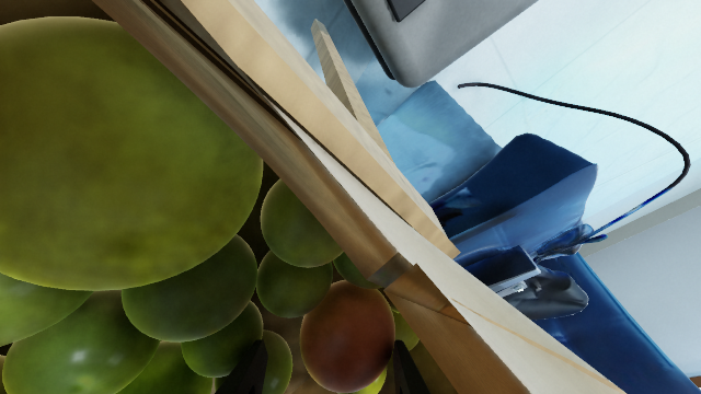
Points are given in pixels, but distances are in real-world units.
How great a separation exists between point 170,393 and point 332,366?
0.065m

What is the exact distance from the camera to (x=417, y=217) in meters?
0.133

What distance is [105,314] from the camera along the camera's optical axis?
0.253ft

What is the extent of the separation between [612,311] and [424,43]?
0.707 metres

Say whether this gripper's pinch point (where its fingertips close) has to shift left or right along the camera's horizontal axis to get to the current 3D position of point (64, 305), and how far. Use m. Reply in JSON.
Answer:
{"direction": "left", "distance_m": 0.063}

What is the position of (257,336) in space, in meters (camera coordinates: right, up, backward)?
(-0.041, -0.061, -0.106)

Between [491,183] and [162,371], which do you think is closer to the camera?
[162,371]

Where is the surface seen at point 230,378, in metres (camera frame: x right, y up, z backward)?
(-0.041, -0.062, -0.084)

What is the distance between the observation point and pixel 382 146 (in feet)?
0.778

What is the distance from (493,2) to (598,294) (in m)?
0.669

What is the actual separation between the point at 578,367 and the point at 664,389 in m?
0.739

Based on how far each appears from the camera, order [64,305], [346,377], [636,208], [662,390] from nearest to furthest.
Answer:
[64,305]
[346,377]
[636,208]
[662,390]

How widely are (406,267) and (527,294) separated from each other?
731mm

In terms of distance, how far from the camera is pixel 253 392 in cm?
9.4

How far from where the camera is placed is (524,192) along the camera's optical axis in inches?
13.66

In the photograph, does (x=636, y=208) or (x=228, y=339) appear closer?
(x=228, y=339)

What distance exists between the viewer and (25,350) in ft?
0.222

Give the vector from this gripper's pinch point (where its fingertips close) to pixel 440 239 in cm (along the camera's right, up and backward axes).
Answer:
(6.7, 3.9, -4.8)

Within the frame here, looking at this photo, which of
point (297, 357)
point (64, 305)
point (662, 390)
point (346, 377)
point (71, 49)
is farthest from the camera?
point (662, 390)

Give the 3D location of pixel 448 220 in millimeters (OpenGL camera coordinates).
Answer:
(165, -40, -410)

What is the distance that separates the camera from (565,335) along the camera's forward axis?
1.895 feet

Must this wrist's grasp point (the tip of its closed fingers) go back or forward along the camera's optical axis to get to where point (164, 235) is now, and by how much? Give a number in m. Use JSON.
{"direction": "back", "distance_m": 0.066}

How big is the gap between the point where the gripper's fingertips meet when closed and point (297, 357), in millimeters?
98

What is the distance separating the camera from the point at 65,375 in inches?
2.68

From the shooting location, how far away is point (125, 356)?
77 mm

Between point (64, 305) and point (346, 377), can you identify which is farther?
point (346, 377)

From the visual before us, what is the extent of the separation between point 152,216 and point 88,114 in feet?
0.052
